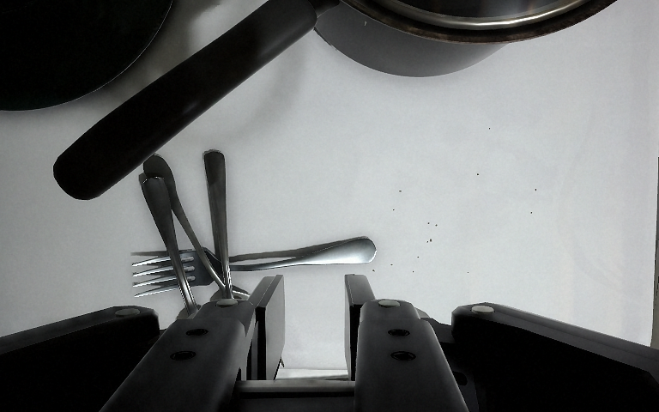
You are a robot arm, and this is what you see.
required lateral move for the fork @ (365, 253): right
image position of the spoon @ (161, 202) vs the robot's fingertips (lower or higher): higher
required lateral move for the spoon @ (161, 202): left
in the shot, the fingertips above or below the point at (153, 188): below
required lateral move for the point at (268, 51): left
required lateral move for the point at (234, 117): left
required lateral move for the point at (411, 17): right
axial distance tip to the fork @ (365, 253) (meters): 0.19
